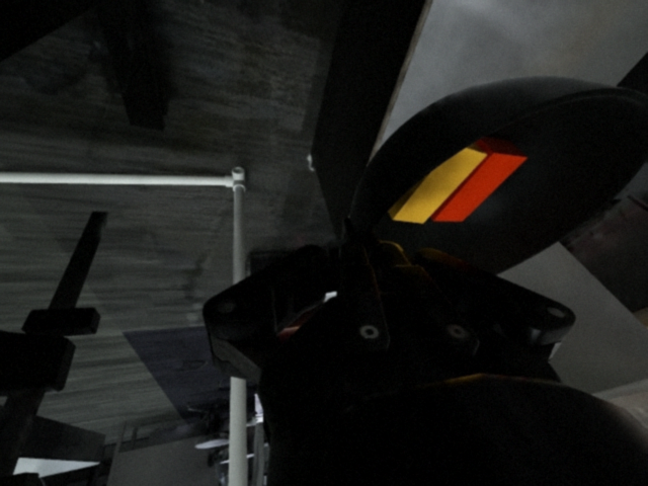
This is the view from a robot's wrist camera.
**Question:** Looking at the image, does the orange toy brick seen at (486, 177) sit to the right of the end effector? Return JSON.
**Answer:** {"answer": true}

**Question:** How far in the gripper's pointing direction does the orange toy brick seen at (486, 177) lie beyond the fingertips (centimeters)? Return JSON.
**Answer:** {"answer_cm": 2.0}

